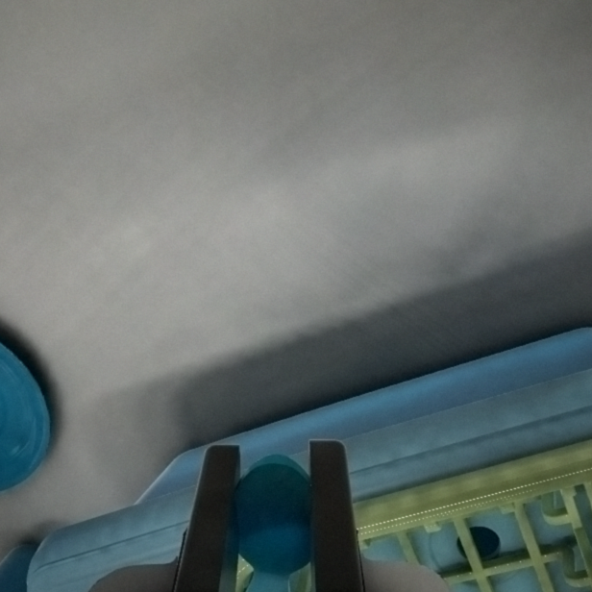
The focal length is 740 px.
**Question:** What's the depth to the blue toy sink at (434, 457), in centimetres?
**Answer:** It's 23.3 cm away.

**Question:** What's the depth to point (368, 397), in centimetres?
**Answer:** It's 32.7 cm away.

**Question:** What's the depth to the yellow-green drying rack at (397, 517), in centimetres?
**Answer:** It's 23.0 cm away.

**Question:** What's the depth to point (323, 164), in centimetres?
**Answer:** It's 30.1 cm away.

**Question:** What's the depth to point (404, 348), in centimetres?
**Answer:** It's 32.7 cm away.

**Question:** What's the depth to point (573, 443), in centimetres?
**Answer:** It's 22.4 cm away.

